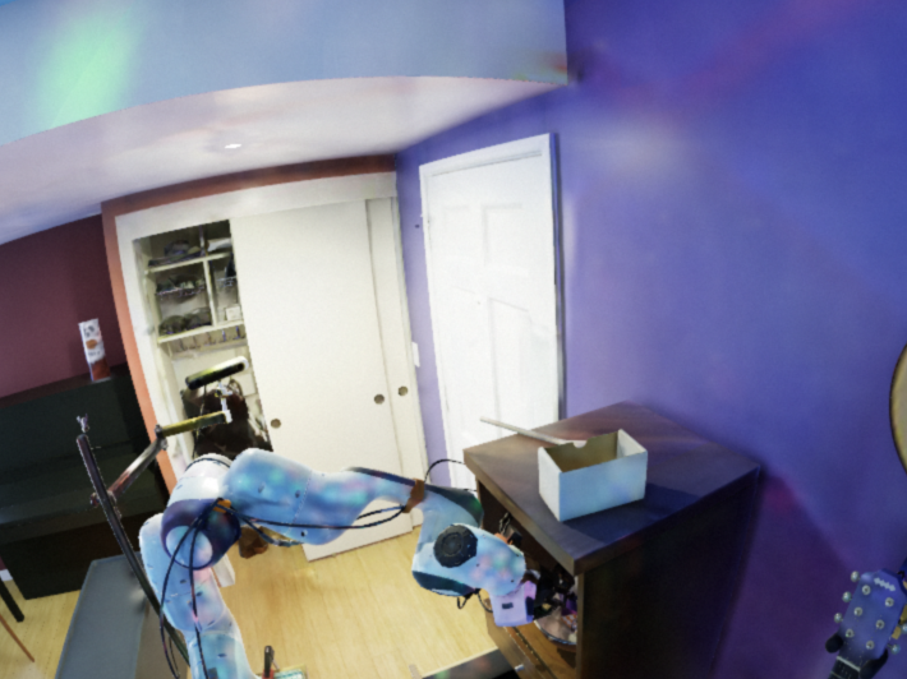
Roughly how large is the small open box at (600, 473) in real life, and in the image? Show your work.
Physical size ≈ 16.5 cm
Edges: (539, 487), (646, 463)
Size in the image = sqrt((646 - 539)^2 + (487 - 463)^2) = 110 px
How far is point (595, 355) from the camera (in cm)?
123.1
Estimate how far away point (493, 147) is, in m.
1.399
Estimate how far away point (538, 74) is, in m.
1.018
